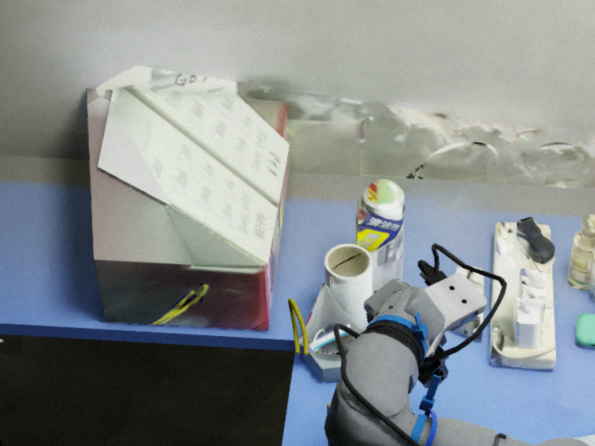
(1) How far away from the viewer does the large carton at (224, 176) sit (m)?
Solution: Somewhere near 1.94 m.
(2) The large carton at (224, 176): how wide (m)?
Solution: About 0.24 m, judging by the image.
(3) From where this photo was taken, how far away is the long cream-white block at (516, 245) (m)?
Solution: It's about 2.00 m away.
